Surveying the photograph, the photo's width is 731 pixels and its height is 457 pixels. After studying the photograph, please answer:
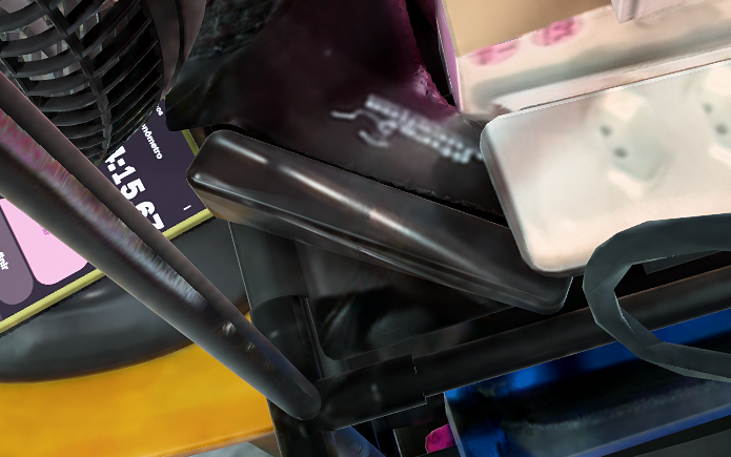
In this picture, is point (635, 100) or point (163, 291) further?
point (635, 100)

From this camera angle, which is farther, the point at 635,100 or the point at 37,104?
the point at 635,100

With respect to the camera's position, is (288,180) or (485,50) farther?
(288,180)

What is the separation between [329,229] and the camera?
1.270 ft

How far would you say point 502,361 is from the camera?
389mm

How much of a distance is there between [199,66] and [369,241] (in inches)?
4.20

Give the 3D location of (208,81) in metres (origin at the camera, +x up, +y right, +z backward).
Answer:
(0.058, -0.062, -0.424)

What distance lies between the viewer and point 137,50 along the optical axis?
265mm

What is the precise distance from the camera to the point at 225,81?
420mm

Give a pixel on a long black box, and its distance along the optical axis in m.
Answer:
(333, 201), 0.388 m

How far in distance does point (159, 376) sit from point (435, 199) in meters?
0.237

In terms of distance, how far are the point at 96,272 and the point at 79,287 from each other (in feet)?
0.043

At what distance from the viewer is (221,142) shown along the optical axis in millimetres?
391

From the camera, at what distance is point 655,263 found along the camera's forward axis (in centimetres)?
40.0

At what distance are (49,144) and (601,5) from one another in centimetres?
24.5

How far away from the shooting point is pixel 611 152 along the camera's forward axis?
0.375 m

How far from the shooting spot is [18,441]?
58.6 cm

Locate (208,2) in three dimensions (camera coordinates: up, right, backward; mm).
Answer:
(94, -65, -444)
